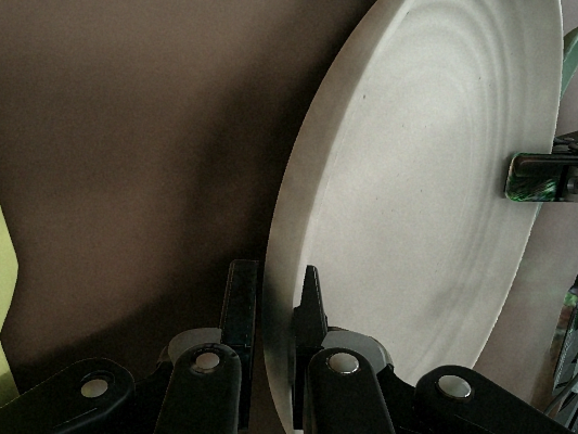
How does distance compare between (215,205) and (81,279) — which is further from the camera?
(215,205)

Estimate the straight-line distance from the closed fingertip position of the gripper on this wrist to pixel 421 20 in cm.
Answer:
10.3

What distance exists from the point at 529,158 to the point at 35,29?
0.222m

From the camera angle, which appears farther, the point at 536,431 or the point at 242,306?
the point at 242,306

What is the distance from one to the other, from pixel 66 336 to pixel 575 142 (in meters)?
0.275

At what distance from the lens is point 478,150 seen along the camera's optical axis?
8.99 inches

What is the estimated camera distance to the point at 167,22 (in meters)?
0.096

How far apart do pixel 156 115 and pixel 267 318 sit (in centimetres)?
5.5

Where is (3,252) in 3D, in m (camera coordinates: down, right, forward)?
(0.006, -0.051, 0.080)

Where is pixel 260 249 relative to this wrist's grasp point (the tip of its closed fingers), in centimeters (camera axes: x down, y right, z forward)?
(-1.3, -0.5, 1.0)

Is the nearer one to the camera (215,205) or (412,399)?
(412,399)

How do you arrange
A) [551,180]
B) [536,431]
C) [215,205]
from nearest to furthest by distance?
[536,431] → [215,205] → [551,180]

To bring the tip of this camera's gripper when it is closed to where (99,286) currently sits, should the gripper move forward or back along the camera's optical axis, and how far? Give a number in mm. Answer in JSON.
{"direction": "back", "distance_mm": 27}

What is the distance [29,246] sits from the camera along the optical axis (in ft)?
0.286

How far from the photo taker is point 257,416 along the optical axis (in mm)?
162

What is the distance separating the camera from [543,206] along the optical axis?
38.7cm

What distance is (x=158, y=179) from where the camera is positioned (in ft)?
0.344

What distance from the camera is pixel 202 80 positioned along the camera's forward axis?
10.6cm

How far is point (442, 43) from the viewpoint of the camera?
17.2 centimetres

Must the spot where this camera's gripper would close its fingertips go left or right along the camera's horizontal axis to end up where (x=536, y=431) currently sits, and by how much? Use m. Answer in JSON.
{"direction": "right", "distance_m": 0.040}

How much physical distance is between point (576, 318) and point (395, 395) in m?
0.689

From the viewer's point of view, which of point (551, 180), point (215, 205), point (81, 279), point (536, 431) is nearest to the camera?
point (536, 431)

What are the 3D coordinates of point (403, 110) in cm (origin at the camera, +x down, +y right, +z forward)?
(-3.8, 4.0, 16.3)

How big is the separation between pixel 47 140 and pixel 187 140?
3.2 cm

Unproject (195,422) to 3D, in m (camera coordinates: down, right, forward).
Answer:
(0.031, -0.014, 0.068)

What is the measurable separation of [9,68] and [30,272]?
0.039 meters

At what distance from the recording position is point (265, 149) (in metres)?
0.128
